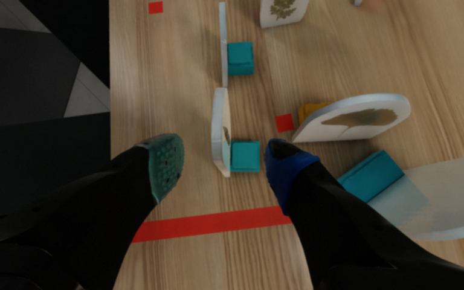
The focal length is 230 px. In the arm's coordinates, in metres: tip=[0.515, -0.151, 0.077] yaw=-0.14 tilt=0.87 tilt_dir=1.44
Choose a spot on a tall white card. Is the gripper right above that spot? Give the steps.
Tall white card: pixel (233, 158)
Spot straight below the gripper: (234, 165)
Offset right in the picture ~ -0.001 m
Offset up in the picture ~ 0.007 m
Picture right, in the arm's axes = (cos(yaw), sin(yaw)) = (cos(-0.14), sin(-0.14)) = (0.990, -0.140)
Picture up, in the arm's axes = (-sin(yaw), cos(yaw)) = (0.140, 0.990)
Move = offset right * picture right + offset up * picture up = -0.001 * (0.990, -0.140) + 0.007 * (0.140, 0.990) = (0.000, 0.007) m
Target = tip + move = (0.515, -0.151) + (0.000, 0.007) = (0.515, -0.144) m
Length of the move = sqrt(0.000**2 + 0.007**2) = 0.007 m
Lined up (within 0.02 m)? 0.007 < 0.02, so yes
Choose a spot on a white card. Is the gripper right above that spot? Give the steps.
White card: pixel (343, 121)
Spot straight below the gripper: (234, 165)
Offset right in the picture ~ 0.098 m
Offset up in the picture ~ 0.038 m
Picture right, in the arm's axes = (cos(yaw), sin(yaw)) = (cos(-0.14), sin(-0.14)) = (0.990, -0.140)
Picture up, in the arm's axes = (-sin(yaw), cos(yaw)) = (0.140, 0.990)
Move = offset right * picture right + offset up * picture up = 0.098 * (0.990, -0.140) + 0.038 * (0.140, 0.990) = (0.102, 0.024) m
Target = tip + move = (0.515, -0.151) + (0.102, 0.024) = (0.617, -0.127) m
Length of the move = sqrt(0.102**2 + 0.024**2) = 0.105 m
Lined up (within 0.02 m)? 0.105 >= 0.02, so no
